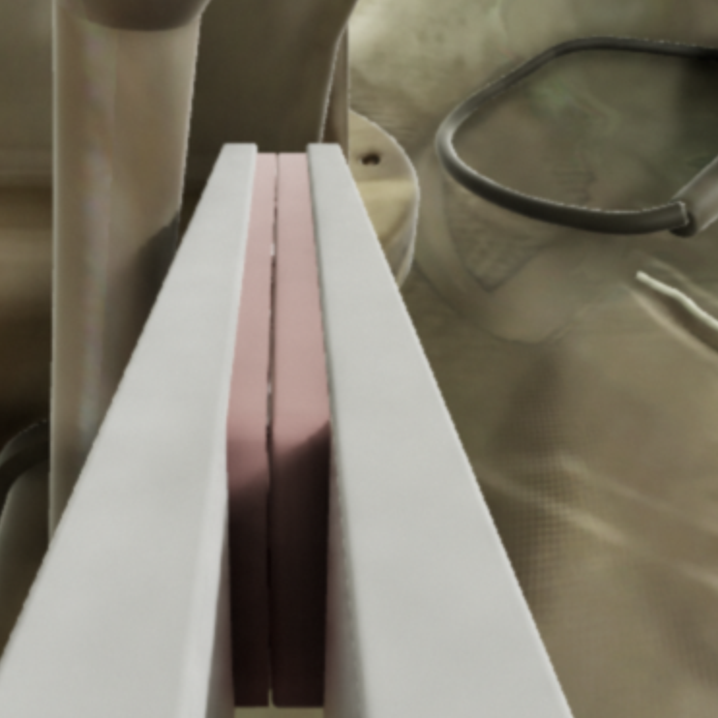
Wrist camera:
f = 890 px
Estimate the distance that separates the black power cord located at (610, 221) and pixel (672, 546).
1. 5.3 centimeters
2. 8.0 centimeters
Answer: 2. 8.0 centimeters
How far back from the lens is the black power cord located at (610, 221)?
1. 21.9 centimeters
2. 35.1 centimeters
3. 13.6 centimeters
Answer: 1. 21.9 centimeters
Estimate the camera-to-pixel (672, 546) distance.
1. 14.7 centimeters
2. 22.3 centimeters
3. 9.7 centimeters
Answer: 2. 22.3 centimeters
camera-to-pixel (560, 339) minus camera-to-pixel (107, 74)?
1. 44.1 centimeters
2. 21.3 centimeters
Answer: 2. 21.3 centimeters
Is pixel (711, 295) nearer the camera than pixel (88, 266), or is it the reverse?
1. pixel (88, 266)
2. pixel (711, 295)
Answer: 1. pixel (88, 266)
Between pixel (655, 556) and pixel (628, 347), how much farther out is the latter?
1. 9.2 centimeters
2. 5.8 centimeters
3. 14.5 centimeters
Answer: 2. 5.8 centimeters
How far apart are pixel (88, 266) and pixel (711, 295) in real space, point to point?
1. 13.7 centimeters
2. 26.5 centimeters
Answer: 2. 26.5 centimeters
